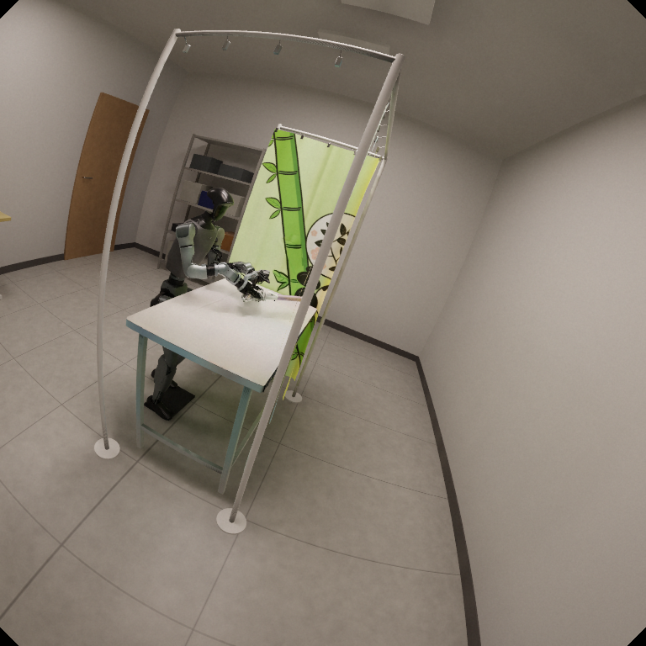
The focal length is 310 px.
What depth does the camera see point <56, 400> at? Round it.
1.2 meters
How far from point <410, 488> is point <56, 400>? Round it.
2.2 meters
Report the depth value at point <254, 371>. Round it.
1.0 meters
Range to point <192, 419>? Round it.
1.6 meters
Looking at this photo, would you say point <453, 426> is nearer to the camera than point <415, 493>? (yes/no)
No
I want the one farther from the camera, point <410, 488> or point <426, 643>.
Point <410, 488>
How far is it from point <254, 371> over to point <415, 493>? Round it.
1.4 meters
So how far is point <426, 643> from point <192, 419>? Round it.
1.7 meters
